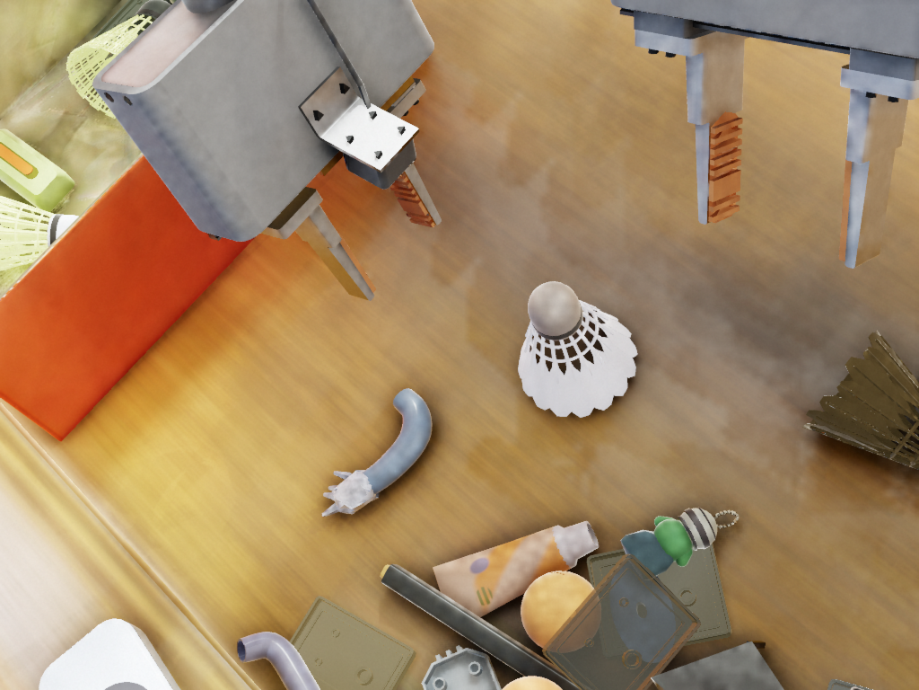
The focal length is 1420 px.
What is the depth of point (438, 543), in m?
0.73
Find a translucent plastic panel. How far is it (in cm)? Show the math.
Pixel: (627, 602)
Edge pixels: (578, 687), (666, 586)
Size in pixels = √((666 − 578)² + (687 − 586)²) = 134 px
True size ≈ 6.3 cm
Distance = focal length × true size / size in pixels = 1420 × 6.3 / 134 = 66.8 cm
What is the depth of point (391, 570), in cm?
71.3
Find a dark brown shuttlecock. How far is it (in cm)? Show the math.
Pixel: (879, 392)
Edge pixels: (860, 448), (895, 352)
Size in pixels = √((895 − 860)² + (448 − 352)²) = 102 px
True size ≈ 4.8 cm
Distance = focal length × true size / size in pixels = 1420 × 4.8 / 102 = 66.8 cm
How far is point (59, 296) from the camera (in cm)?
75.3
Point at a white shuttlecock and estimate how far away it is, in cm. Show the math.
Pixel: (581, 393)
Edge pixels: (569, 414), (587, 303)
Size in pixels = √((587 − 569)² + (414 − 303)²) = 112 px
True size ≈ 5.9 cm
Distance = focal length × true size / size in pixels = 1420 × 5.9 / 112 = 74.8 cm
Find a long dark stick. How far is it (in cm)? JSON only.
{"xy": [451, 617], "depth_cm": 69.5}
